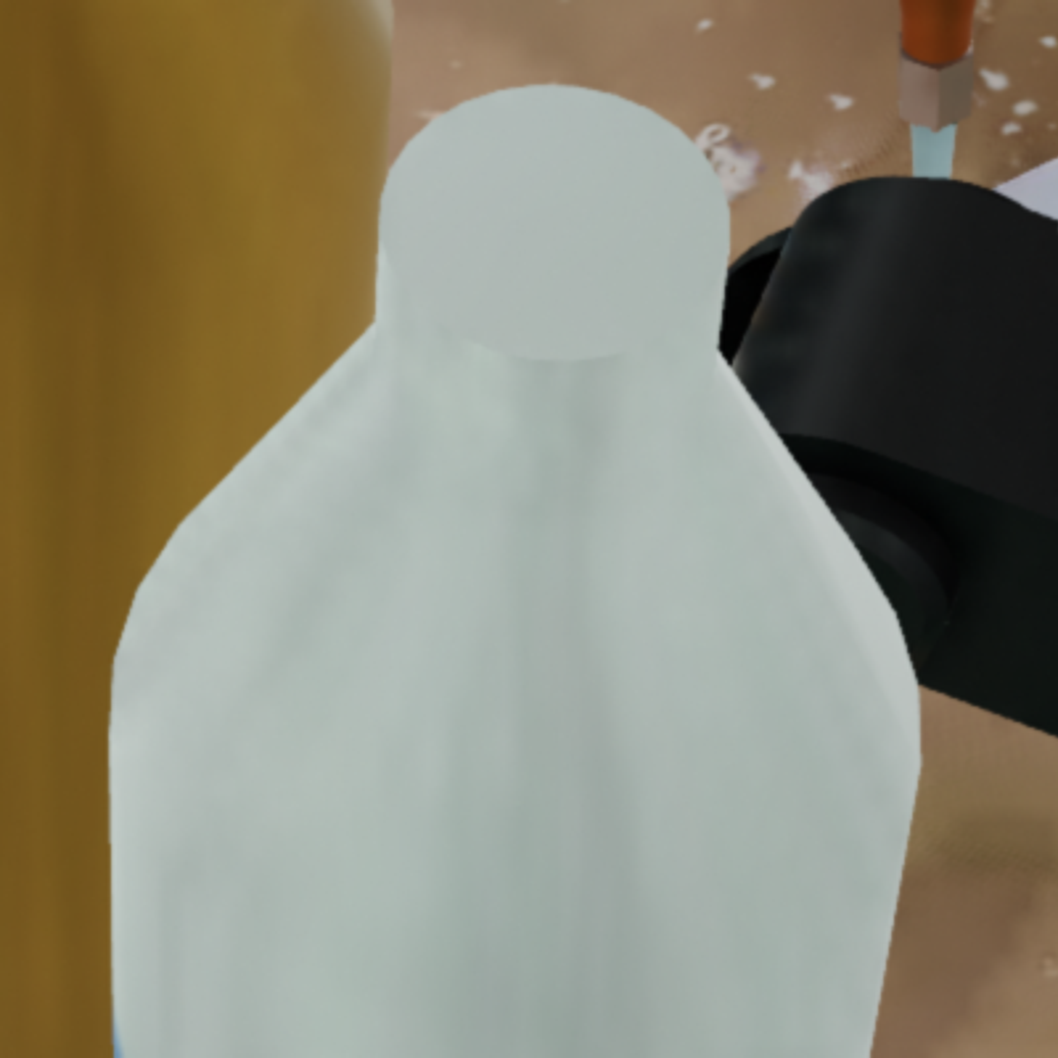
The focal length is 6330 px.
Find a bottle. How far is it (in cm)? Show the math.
Location: (424, 673)
Opposite edges: (148, 571), (869, 571)
Span in the image = 869 - 148 = 721 px
Real span ≈ 6.3 cm
Distance from the camera = focal length × real span / span in the image = 6330 × 6.3 / 721 = 55.3 cm
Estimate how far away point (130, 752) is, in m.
0.554
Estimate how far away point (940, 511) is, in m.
1.011
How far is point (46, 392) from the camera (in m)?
0.592
